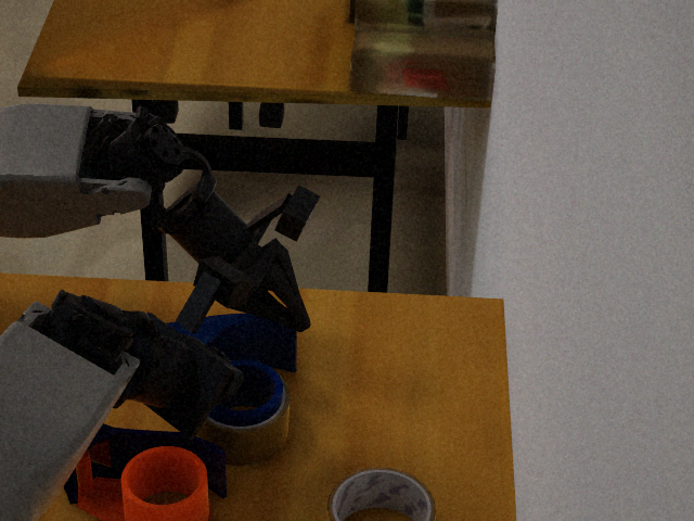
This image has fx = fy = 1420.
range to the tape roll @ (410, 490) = 1.21 m
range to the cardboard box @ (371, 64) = 1.74 m
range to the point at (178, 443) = 1.23 m
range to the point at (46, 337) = 1.02 m
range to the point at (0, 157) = 1.24 m
